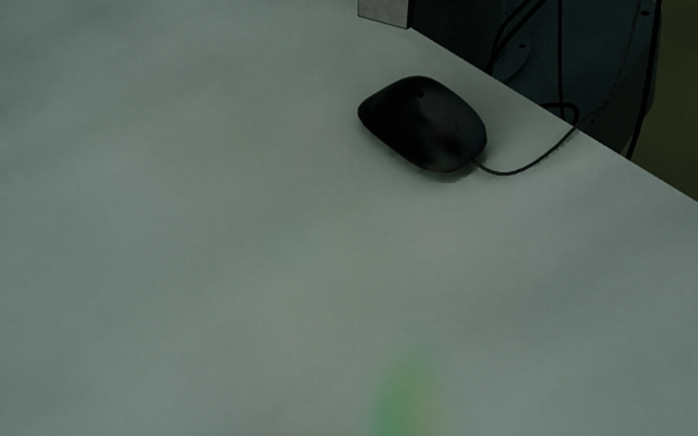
dist the black computer mouse at (x=419, y=110) to the spot at pixel (x=283, y=166) (centimeters): 11.3
the spot at pixel (x=586, y=64) behind the black computer mouse at (x=419, y=110) (depth) (centimeters): 69.7
the spot at pixel (x=410, y=46) depth estimate (centimeters): 94.8
depth reading for the spot at pixel (x=110, y=74) (centimeters): 96.4
deeper object, the spot at pixel (x=283, y=166) vs the spot at pixel (x=596, y=60): spot at pixel (x=596, y=60)
farther target (the spot at pixel (x=389, y=142), the spot at pixel (x=424, y=356)): spot at pixel (x=389, y=142)
